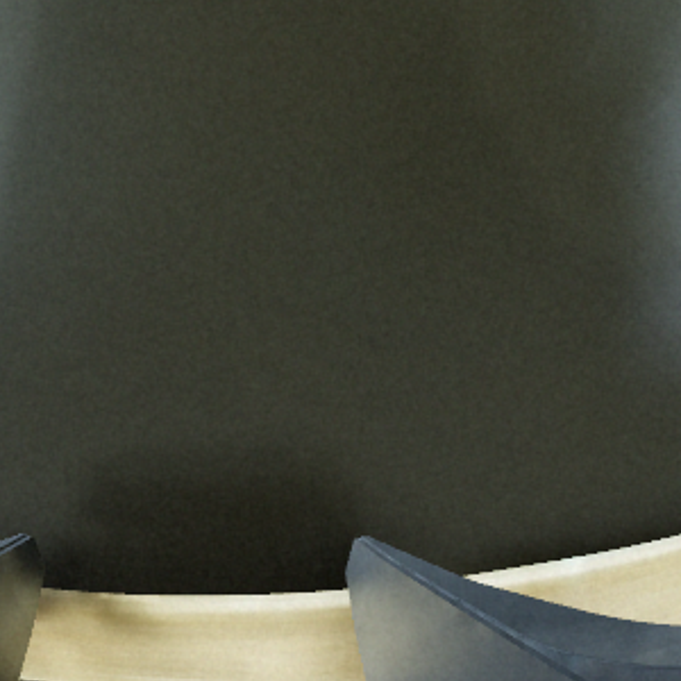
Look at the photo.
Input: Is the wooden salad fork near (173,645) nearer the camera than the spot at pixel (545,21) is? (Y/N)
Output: Y
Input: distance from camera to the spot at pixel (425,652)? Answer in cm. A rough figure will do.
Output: 7 centimeters
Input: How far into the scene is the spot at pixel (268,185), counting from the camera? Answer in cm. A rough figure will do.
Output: 14 centimeters
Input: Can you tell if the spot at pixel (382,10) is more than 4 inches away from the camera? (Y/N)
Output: Y
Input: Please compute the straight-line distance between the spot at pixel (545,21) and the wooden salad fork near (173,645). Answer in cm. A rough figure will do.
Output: 19 centimeters
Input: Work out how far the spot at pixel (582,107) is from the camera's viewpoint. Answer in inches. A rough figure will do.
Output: 6 inches
